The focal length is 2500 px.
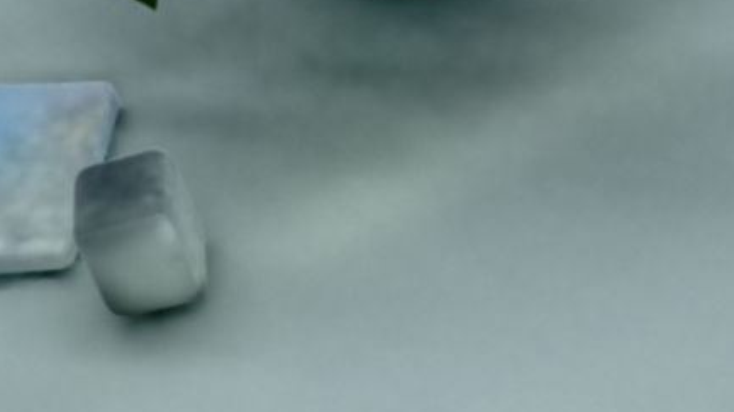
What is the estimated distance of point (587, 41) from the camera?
123.6 cm

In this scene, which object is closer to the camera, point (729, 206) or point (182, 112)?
point (729, 206)

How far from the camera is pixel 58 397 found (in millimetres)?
1155

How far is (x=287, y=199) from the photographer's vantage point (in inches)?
47.66

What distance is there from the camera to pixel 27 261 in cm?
121.1

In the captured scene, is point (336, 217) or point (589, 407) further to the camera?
point (336, 217)

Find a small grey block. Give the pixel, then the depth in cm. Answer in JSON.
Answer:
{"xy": [127, 261], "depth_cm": 114.8}

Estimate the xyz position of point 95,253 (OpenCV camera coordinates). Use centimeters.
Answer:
(-12.4, 2.2, 114.3)

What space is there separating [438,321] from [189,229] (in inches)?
4.95

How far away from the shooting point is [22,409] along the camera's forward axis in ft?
3.79

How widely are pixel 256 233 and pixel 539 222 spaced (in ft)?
0.46

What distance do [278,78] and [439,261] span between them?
0.559ft

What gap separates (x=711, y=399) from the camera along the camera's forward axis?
1.06 m

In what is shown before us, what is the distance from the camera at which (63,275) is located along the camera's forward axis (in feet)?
3.98

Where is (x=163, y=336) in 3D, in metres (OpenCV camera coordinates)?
(-0.095, 0.061, 1.166)

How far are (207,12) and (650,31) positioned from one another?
0.24 m

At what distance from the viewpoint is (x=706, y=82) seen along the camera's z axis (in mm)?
1194

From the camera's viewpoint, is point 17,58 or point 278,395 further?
point 17,58
